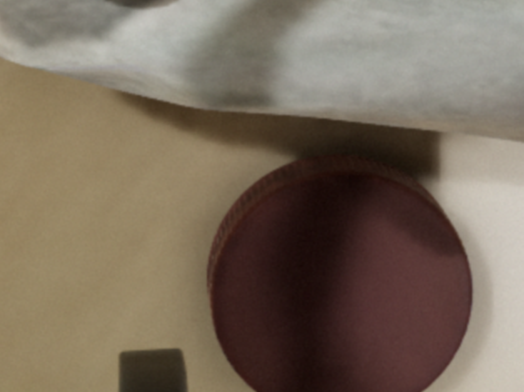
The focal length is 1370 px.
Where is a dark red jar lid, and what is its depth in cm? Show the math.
Position in the image: (336, 324)
Edge pixels: (206, 286), (472, 286)
Apparent span = 472 - 206 = 266 px
Physical span: about 4.1 cm
Distance from the camera = focal length * physical span / apparent span = 1370 * 4.1 / 266 = 21.1 cm
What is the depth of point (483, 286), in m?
0.222
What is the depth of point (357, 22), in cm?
15.9
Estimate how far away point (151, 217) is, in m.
0.219
